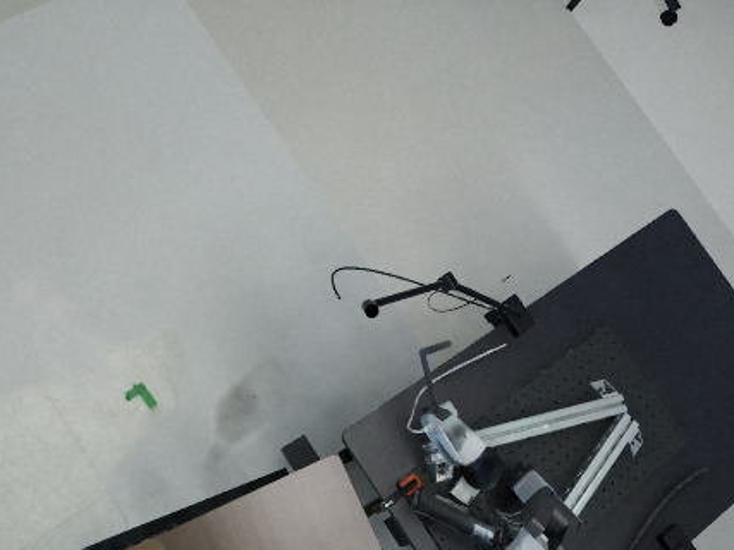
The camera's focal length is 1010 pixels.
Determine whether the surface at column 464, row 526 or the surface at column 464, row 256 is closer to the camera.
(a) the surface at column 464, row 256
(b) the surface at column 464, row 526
(b)
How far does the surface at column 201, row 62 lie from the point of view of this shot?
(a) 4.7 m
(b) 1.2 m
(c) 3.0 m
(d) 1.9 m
(c)
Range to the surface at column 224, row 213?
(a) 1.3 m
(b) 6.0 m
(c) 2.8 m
(c)
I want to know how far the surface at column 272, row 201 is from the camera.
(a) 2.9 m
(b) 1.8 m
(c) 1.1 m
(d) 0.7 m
(a)
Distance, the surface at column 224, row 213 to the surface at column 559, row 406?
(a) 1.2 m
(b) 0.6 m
(a)
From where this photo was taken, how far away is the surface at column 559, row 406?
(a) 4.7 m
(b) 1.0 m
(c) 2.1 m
(c)
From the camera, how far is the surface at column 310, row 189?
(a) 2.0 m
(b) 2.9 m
(b)
